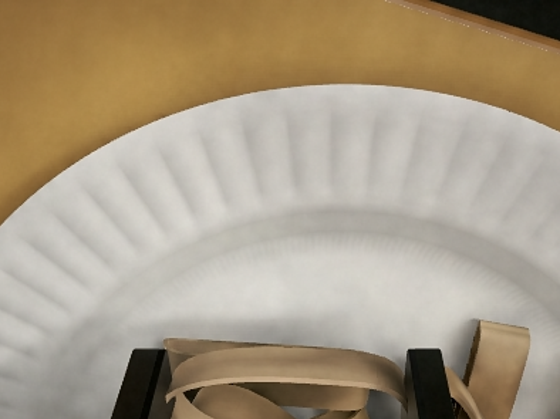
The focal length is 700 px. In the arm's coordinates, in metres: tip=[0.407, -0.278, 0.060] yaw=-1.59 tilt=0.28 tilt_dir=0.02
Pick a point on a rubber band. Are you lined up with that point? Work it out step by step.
Rubber band: at (491, 391)
Spot straight below the gripper: (295, 313)
Offset right in the image ≈ 0.050 m
Offset up in the image ≈ -0.017 m
Image right, in the arm's axes = (cos(yaw), sin(yaw)) = (cos(-1.59), sin(-1.59)) = (-0.019, -1.000)
Image up, in the arm's axes = (-sin(yaw), cos(yaw)) = (1.000, -0.019)
Move = offset right × image right + offset up × image up = 0.050 × (-0.019, -1.000) + (-0.017) × (1.000, -0.019) = (-0.018, -0.050) m
Target = tip + move = (0.407, -0.278) + (-0.018, -0.050) = (0.389, -0.328) m
Distance to move = √((-0.018)² + (-0.050)²) = 0.053 m
Lined up (within 0.02 m)? 0.053 ≥ 0.02, so no
